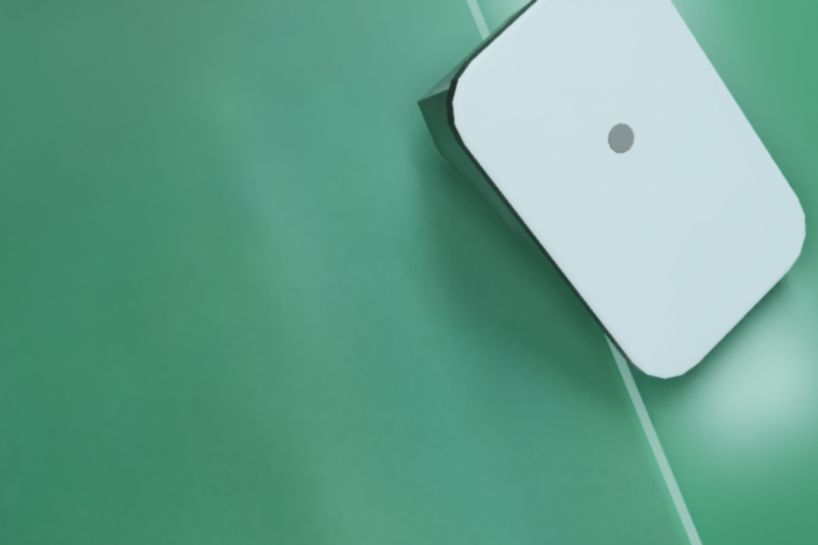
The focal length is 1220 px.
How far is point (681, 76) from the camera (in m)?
0.210
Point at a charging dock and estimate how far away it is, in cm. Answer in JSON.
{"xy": [669, 251], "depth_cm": 21.6}
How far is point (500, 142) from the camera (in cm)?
19.9
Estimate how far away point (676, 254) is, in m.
0.216
